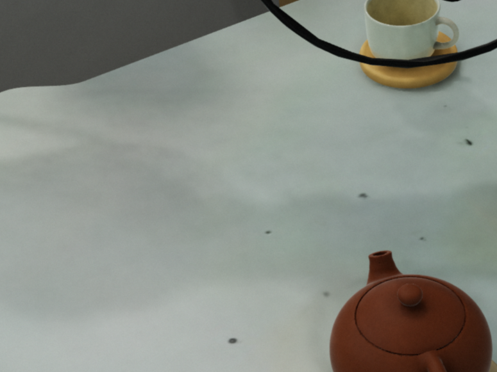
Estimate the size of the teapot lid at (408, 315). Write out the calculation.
Real size: about 5.7 cm
Endpoints: (356, 315), (464, 315)
Size in pixels = 464 - 356 = 108 px
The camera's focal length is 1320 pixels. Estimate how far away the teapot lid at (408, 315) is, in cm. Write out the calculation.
Depth = focal length * real size / size in pixels = 1320 * 5.7 / 108 = 69.7 cm
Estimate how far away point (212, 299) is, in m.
0.81
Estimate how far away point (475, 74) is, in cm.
96.9
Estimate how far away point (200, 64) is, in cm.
99.9
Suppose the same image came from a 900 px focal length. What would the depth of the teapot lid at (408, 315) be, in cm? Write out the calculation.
Depth = focal length * real size / size in pixels = 900 * 5.7 / 108 = 47.5 cm
